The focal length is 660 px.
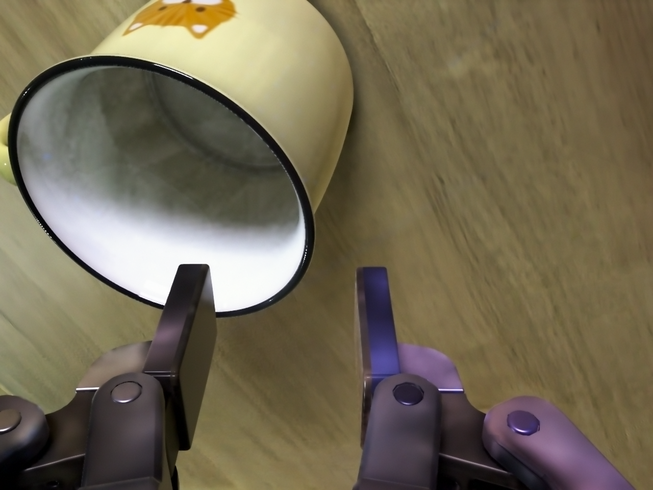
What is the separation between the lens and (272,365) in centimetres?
38.5

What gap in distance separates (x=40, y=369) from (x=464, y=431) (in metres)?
0.409

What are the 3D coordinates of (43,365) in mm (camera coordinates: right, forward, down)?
(-193, 450, 82)

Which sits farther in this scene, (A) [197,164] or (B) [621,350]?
(B) [621,350]

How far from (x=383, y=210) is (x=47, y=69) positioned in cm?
15.4

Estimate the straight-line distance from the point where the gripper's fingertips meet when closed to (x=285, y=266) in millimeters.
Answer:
51

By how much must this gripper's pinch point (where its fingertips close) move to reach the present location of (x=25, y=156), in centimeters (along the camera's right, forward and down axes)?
(-8.1, 4.2, -3.9)

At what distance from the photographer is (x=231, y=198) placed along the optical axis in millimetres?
266

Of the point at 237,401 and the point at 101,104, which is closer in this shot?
the point at 101,104

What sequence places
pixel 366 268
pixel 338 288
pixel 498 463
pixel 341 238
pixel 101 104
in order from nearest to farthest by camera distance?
pixel 498 463
pixel 366 268
pixel 101 104
pixel 341 238
pixel 338 288

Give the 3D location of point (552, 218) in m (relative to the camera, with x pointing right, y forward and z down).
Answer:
(0.092, 0.270, -0.011)

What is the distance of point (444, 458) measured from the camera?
11.0 centimetres

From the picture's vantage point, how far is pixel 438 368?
0.417 ft

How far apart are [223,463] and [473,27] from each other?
365 millimetres

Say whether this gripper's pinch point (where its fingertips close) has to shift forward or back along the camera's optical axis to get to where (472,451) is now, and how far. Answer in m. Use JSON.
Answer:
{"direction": "back", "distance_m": 0.048}

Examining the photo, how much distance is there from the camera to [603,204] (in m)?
0.260

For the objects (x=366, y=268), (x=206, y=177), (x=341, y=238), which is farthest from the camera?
(x=341, y=238)

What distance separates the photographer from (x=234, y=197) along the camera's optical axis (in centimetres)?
26.7

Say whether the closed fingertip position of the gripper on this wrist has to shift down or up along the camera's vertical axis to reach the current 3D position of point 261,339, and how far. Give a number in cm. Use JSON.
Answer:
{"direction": "down", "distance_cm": 4.1}

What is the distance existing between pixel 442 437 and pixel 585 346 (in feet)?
0.740

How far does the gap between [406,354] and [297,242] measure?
0.258ft

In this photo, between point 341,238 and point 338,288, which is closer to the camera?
point 341,238

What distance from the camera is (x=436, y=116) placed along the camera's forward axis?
0.252 meters

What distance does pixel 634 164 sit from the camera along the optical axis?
9.66 inches

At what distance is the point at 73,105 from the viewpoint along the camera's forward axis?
209 mm

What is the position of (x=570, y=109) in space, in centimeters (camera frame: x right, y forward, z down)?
(8.8, 23.8, -4.8)

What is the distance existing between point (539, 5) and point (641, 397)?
20.8 cm
